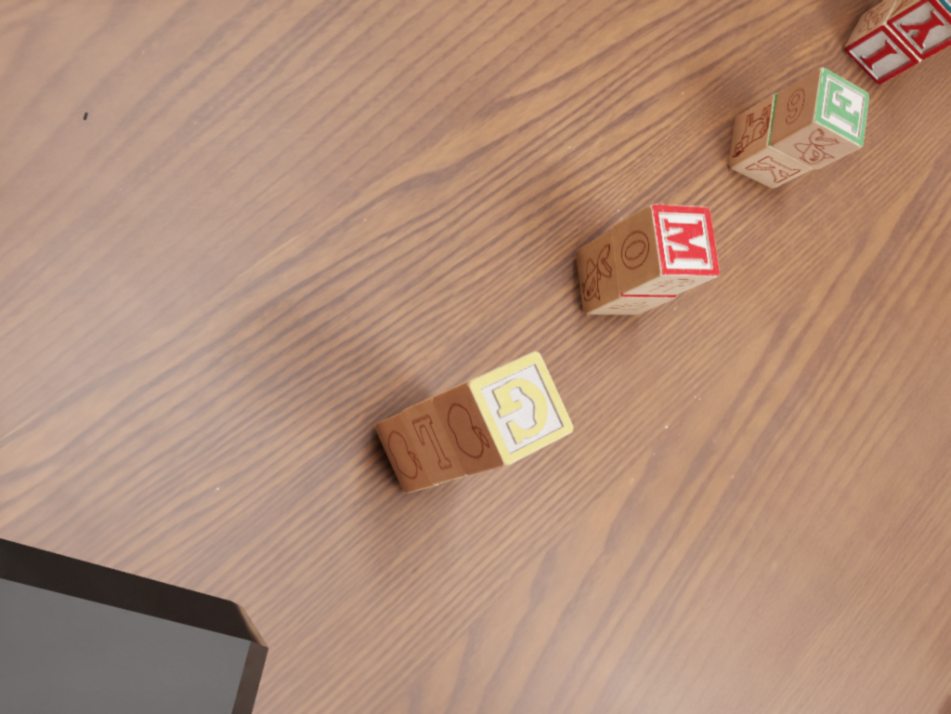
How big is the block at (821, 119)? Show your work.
True size ≈ 4.7 cm
Endpoints: (777, 96), (863, 142)
Size in pixels = √((863 − 777)² + (142 − 96)²) = 98 px
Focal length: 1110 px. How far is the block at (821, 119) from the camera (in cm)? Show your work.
Distance = focal length × true size ÷ size in pixels = 1110 × 4.7 ÷ 98 = 53.2 cm
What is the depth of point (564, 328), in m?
0.48
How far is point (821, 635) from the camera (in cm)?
51.1
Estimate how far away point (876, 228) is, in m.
0.58
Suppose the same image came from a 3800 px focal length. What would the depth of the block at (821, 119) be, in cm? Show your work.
Distance = focal length × true size ÷ size in pixels = 3800 × 4.7 ÷ 98 = 182.2 cm
